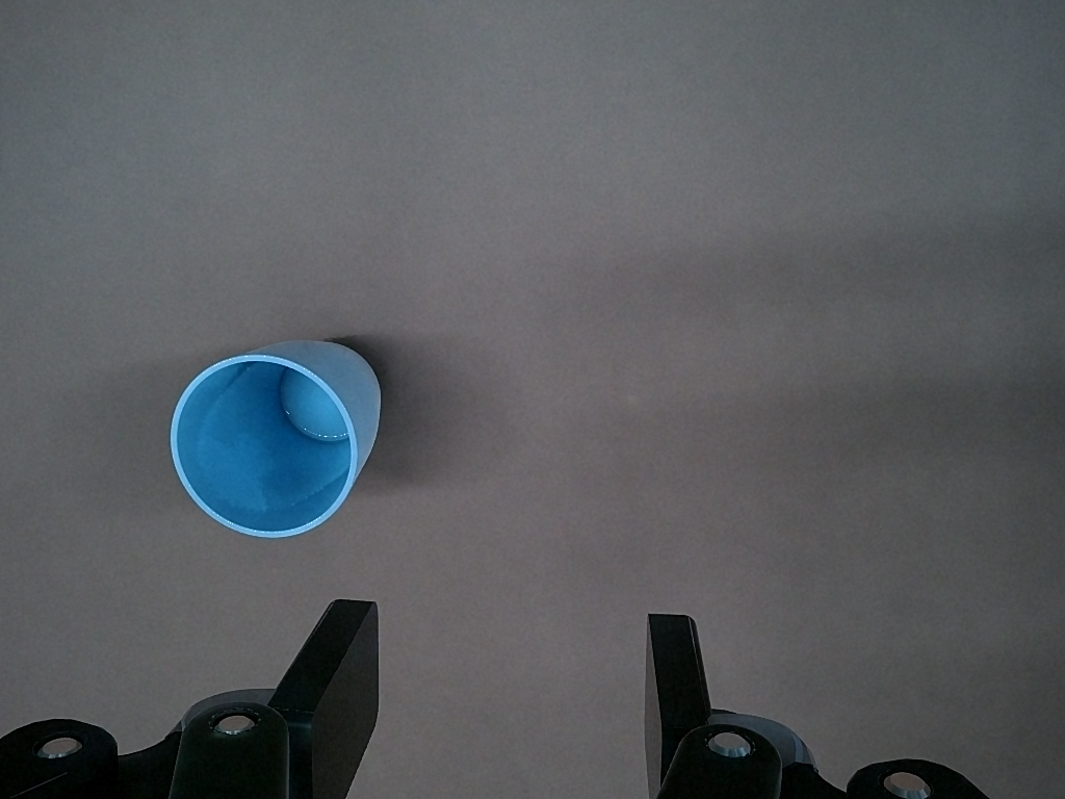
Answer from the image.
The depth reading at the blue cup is 18.5 inches.
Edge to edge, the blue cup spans 3.4 inches.
